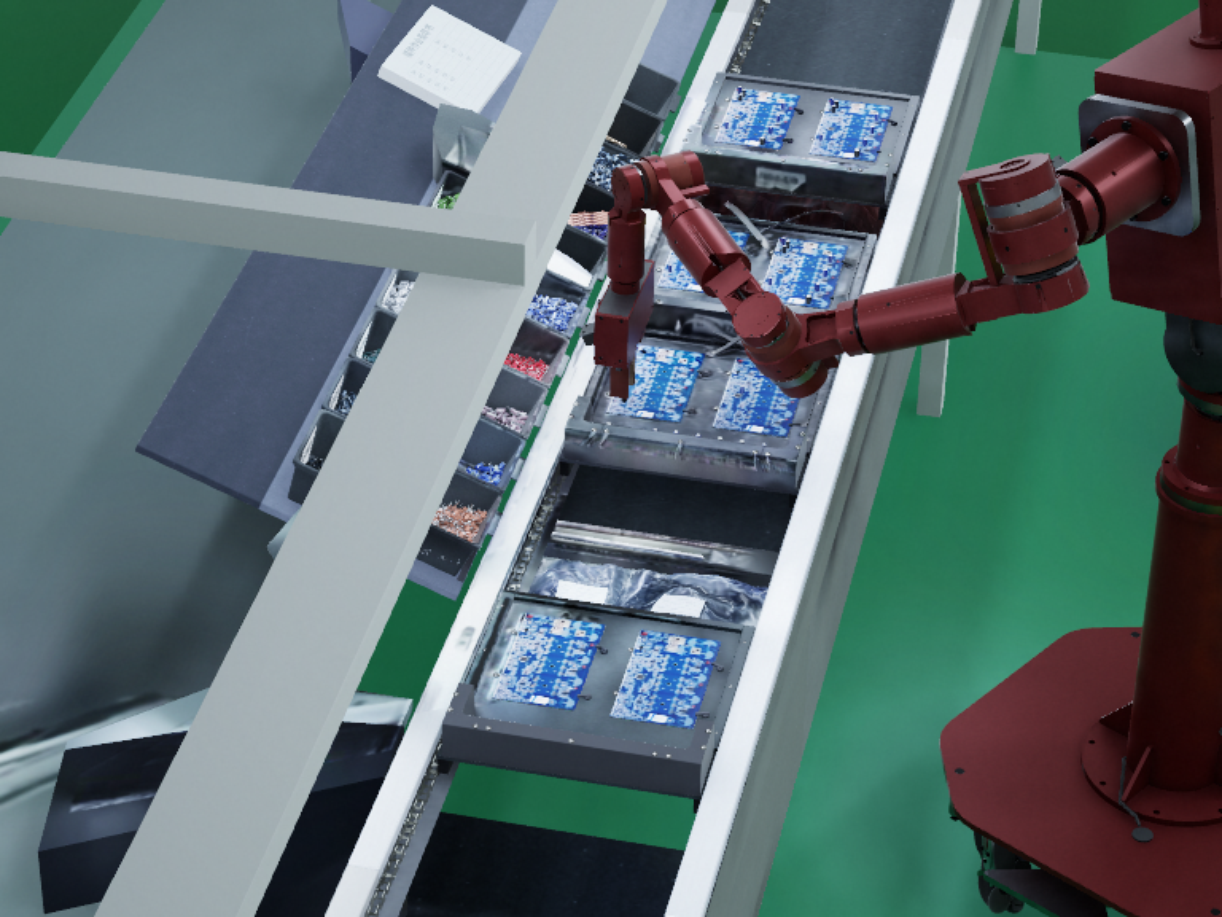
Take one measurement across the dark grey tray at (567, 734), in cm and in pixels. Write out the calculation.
Actual size ≈ 30.1 cm
Edges: (466, 679), (726, 720)
Size in the image = √((726 - 466)² + (720 - 679)²) = 263 px
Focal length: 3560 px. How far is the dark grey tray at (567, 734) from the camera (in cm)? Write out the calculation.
Distance = focal length × actual size / size in the image = 3560 × 30.1 / 263 = 407.4 cm
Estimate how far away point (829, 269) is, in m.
4.78
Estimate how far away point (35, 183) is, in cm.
298.1
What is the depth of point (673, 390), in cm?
453.6
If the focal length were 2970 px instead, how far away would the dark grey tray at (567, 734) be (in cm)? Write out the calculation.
Distance = focal length × actual size / size in the image = 2970 × 30.1 / 263 = 339.9 cm
